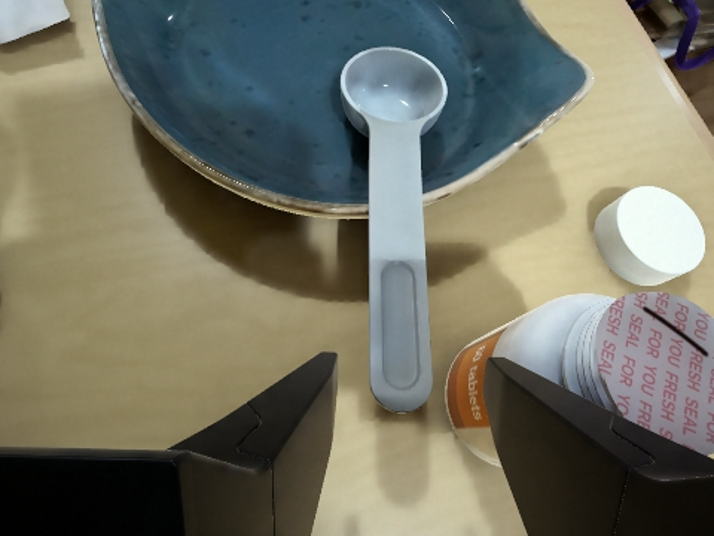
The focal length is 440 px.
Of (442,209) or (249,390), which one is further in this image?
(442,209)

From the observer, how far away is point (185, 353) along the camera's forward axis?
0.167 meters

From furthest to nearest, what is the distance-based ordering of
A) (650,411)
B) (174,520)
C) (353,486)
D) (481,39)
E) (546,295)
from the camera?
(481,39) > (546,295) > (353,486) > (650,411) > (174,520)

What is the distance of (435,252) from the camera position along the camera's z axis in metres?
0.195

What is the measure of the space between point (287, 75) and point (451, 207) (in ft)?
0.313

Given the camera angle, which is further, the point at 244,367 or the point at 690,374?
the point at 244,367

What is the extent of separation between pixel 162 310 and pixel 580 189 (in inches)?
7.83

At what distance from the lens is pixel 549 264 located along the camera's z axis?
0.657 feet

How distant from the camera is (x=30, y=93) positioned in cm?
19.6

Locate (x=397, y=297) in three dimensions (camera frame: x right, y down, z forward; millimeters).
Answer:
(13, 9, 141)

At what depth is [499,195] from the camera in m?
0.210

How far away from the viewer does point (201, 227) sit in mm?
185

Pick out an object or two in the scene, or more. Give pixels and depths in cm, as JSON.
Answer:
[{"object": "white bottle cap", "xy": [643, 249], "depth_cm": 18.9}, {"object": "grey spoon", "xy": [400, 352], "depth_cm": 13.3}]

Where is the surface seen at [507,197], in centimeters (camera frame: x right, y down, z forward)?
(7.3, -3.4, 21.0)

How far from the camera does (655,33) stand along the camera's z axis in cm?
123.5

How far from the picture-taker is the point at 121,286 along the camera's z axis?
17.2 cm

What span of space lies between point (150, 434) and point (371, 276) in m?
0.094

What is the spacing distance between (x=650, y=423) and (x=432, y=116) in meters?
0.130
